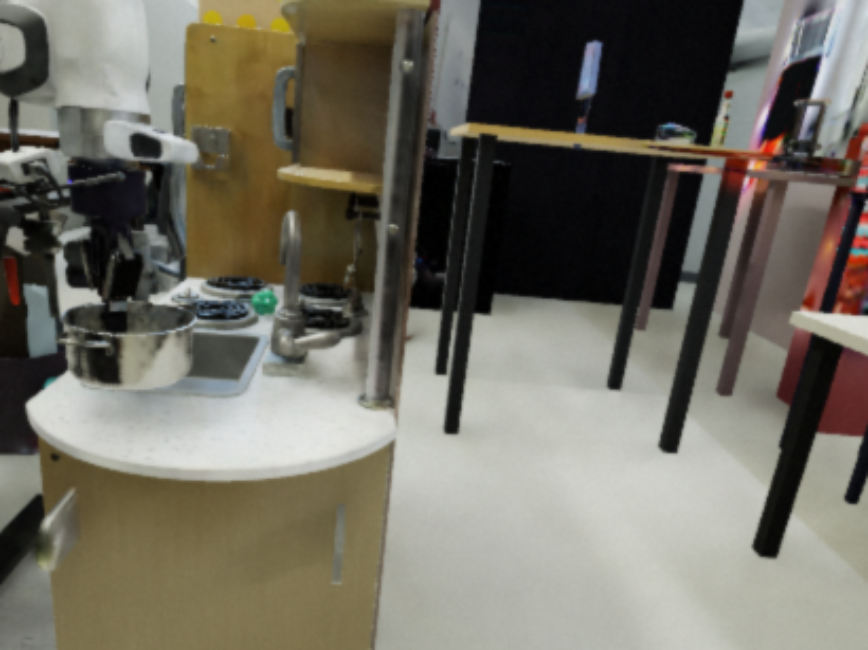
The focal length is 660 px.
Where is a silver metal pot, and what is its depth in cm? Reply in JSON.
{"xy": [155, 346], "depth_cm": 63.0}
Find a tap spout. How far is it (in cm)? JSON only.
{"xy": [288, 257], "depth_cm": 81.0}
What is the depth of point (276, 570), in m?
0.80
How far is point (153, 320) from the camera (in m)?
0.73
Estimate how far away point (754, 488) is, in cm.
191.6
